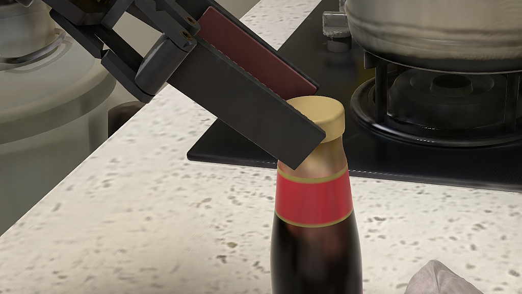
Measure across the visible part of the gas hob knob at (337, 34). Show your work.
Physical size ~ 4.9 cm
Endpoints: (337, 11), (337, 51)
Apparent size = 51 - 11 = 40 px
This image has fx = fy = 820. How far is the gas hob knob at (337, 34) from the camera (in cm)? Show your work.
Distance = focal length * physical size / apparent size = 820 * 4.9 / 40 = 100.5 cm
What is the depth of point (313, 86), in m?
0.42
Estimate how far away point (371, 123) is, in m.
0.80
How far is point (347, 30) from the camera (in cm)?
99.5
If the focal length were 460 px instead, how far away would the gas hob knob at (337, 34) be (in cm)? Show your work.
Distance = focal length * physical size / apparent size = 460 * 4.9 / 40 = 56.4 cm
